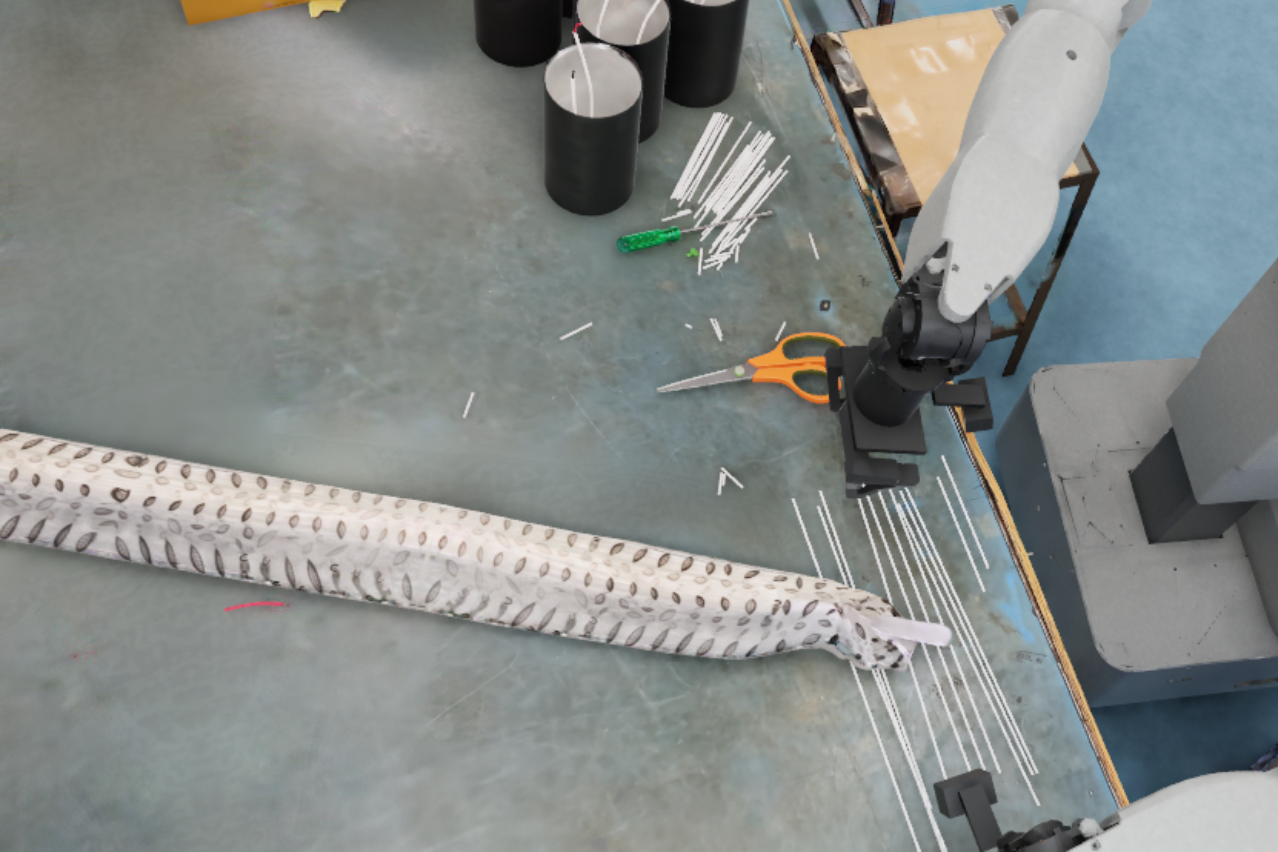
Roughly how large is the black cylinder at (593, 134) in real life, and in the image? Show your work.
Actual size ≈ 18.0 cm
Opposite edges: (593, 43), (593, 216)
Apparent size = 216 - 43 = 173 px
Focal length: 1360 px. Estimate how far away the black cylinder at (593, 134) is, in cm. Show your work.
Distance from the camera = focal length * actual size / apparent size = 1360 * 18.0 / 173 = 141.5 cm
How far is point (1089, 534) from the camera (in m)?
2.012
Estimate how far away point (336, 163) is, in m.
1.412
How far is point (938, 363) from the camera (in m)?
1.090
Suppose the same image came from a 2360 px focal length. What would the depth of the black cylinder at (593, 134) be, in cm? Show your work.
Distance from the camera = focal length * actual size / apparent size = 2360 * 18.0 / 173 = 245.5 cm
